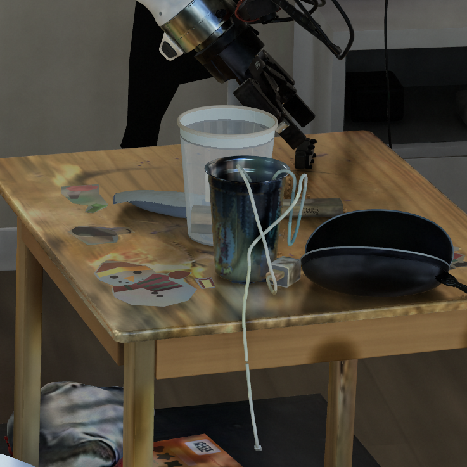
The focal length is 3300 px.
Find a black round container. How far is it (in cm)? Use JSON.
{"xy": [396, 260], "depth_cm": 357.5}
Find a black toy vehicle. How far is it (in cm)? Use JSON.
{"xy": [303, 160], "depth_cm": 401.8}
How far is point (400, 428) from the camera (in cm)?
569.8
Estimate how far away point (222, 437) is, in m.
4.602
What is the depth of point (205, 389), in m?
5.833
